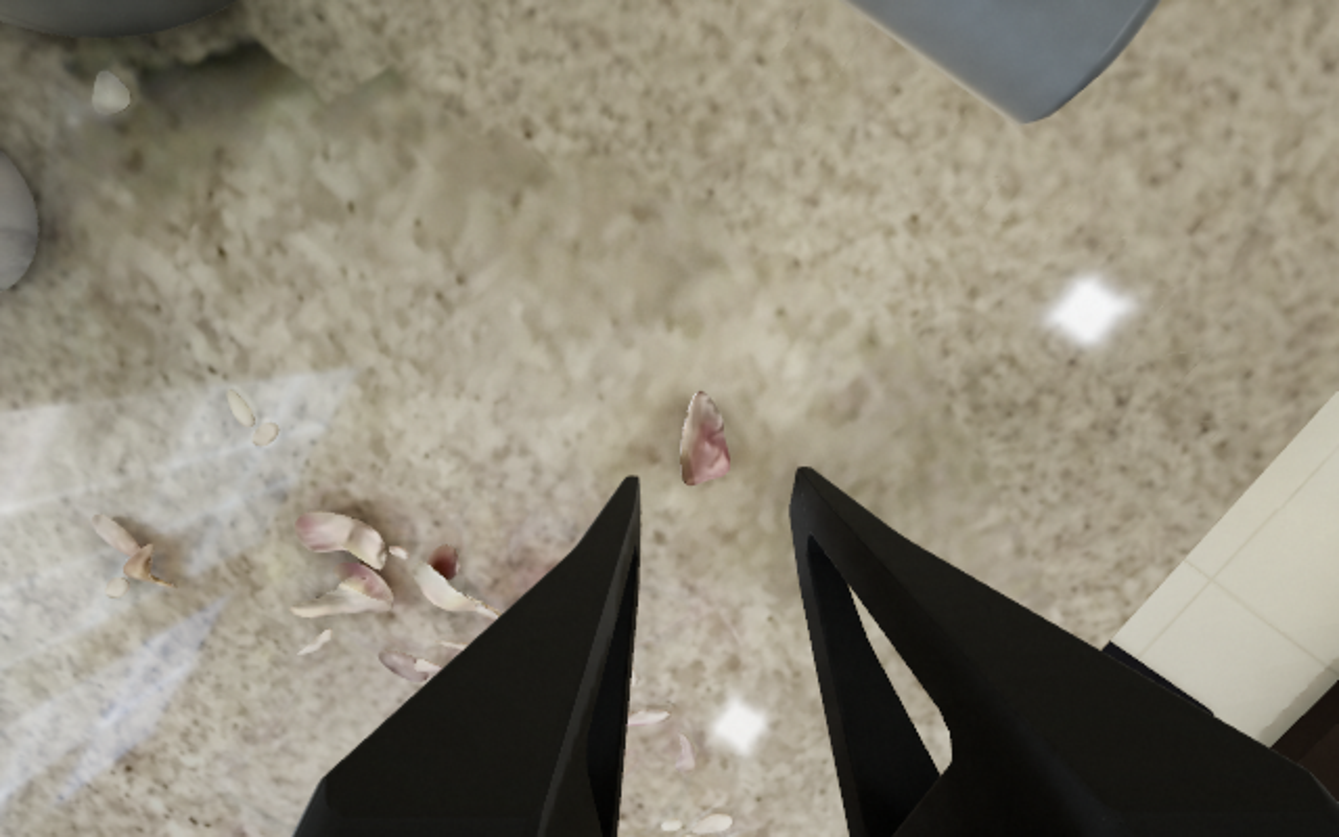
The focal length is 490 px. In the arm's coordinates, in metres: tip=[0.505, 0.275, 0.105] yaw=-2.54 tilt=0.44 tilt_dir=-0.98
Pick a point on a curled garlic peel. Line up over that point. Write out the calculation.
Curled garlic peel: at (373, 589)
Where the gripper would land: (705, 460)
Gap right in the picture: about -0.099 m
Gap up in the picture: about -0.039 m
Picture right, in the arm's axes = (cos(yaw), sin(yaw)) = (cos(-2.54), sin(-2.54)) = (-0.824, -0.566)
Picture up, in the arm's axes = (-sin(yaw), cos(yaw)) = (0.566, -0.824)
Move = gap right * picture right + gap up * picture up = -0.099 * (-0.824, -0.566) + (-0.039) * (0.566, -0.824) = (0.060, 0.088) m
Target = tip + move = (0.505, 0.275) + (0.060, 0.088) = (0.565, 0.363) m
Length of the move = sqrt(0.060^2 + 0.088^2) = 0.107 m
Lined up already (within 0.02 m)? 0.107 >= 0.02, so no
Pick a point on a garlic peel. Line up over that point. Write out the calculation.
Garlic peel: at (312, 534)
Where the gripper would land: (705, 460)
Gap right in the picture: about -0.113 m
Gap up in the picture: about -0.020 m
Picture right, in the arm's axes = (cos(yaw), sin(yaw)) = (cos(-2.54), sin(-2.54)) = (-0.824, -0.566)
Picture up, in the arm's axes = (-sin(yaw), cos(yaw)) = (0.566, -0.824)
Move = gap right * picture right + gap up * picture up = -0.113 * (-0.824, -0.566) + (-0.020) * (0.566, -0.824) = (0.082, 0.080) m
Target = tip + move = (0.505, 0.275) + (0.082, 0.080) = (0.587, 0.355) m
Length of the move = sqrt(0.082^2 + 0.080^2) = 0.115 m
Lined up already (within 0.02 m)? 0.115 >= 0.02, so no
